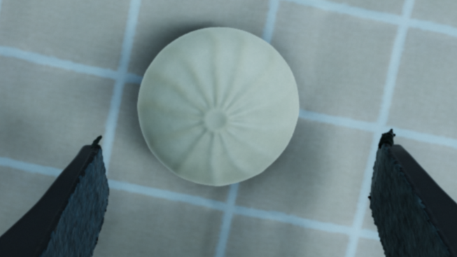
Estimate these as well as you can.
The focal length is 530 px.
(1) Not the length, the width: how wide is the white bun (centimeters)?
Solution: About 4.9 centimeters
(2) What distance separates the white bun from the camera (centimeters)?
Solution: About 15.0 centimeters
